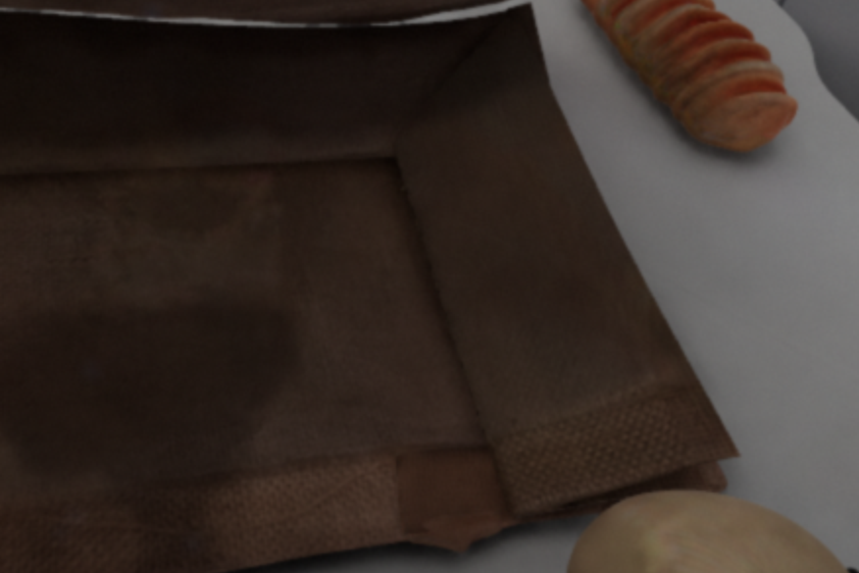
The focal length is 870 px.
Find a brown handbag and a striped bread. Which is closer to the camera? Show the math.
Brown handbag: pixel (279, 260), depth ≈ 33.6 cm
Striped bread: pixel (697, 65), depth ≈ 42.3 cm
Depths: 33.6 < 42.3
Answer: brown handbag
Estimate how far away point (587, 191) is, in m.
0.357
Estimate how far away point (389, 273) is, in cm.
34.2
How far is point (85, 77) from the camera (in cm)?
36.3
